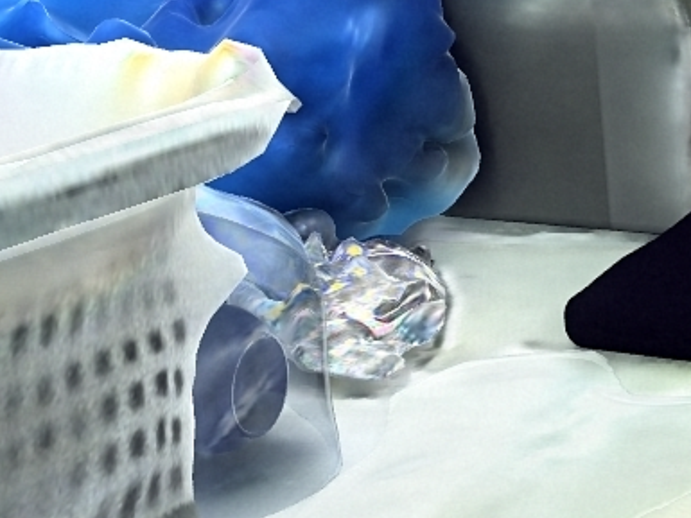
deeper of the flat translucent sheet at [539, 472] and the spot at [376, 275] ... The spot at [376, 275].
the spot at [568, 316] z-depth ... 76.3 centimetres.
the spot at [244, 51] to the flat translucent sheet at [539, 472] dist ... 16.4 centimetres.
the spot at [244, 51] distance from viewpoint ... 59.4 centimetres.
